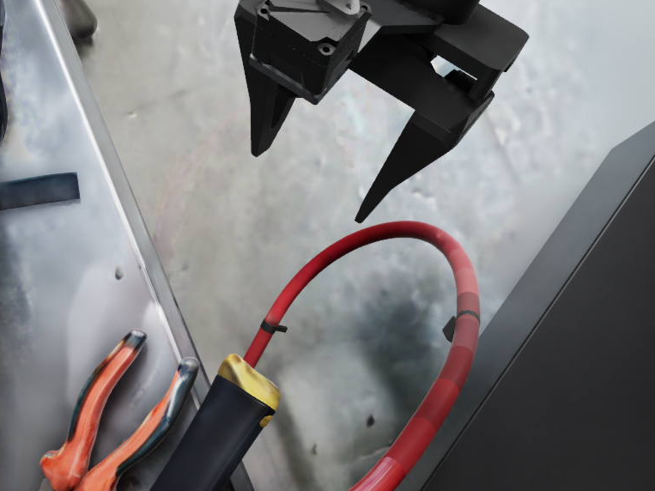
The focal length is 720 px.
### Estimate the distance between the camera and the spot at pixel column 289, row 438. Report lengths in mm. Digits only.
883

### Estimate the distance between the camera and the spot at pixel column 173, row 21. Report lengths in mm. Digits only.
950

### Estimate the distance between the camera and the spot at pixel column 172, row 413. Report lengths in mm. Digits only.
430

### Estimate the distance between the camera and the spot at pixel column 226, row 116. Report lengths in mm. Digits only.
934

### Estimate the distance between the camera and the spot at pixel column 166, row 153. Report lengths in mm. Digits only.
928

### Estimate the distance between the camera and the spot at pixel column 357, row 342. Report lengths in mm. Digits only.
898

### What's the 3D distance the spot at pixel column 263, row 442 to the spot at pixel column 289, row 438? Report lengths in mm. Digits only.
32

